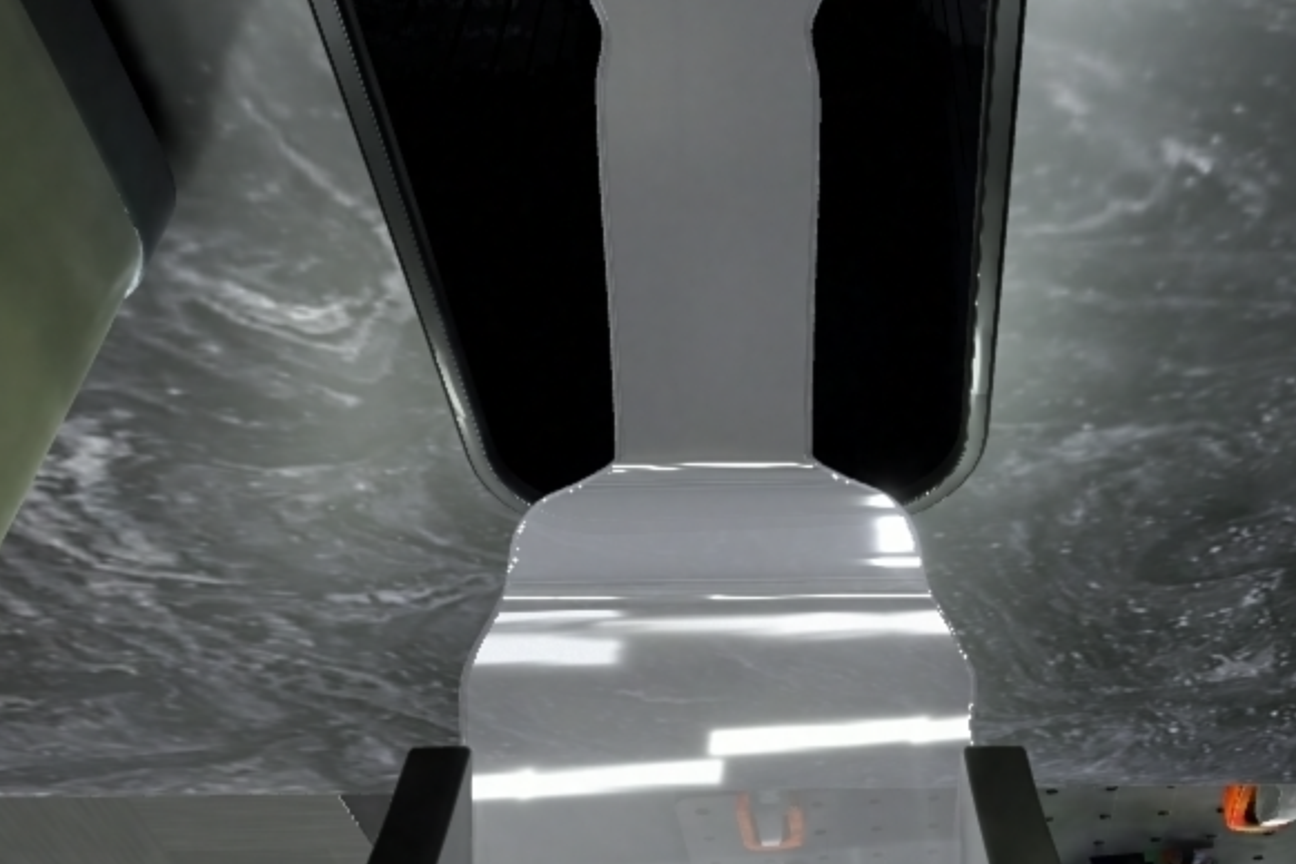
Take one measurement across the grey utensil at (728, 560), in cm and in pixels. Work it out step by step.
Actual size ≈ 4.6 cm
Edges: (507, 560), (924, 560)
Apparent size = 924 − 507 = 417 px
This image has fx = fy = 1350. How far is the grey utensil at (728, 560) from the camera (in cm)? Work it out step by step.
Distance from the camera = focal length × actual size / apparent size = 1350 × 4.6 / 417 = 14.9 cm
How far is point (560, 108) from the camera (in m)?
0.20
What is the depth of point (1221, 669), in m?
0.39
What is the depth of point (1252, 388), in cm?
30.2
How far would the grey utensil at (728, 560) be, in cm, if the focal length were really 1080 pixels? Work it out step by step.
Distance from the camera = focal length × actual size / apparent size = 1080 × 4.6 / 417 = 11.9 cm
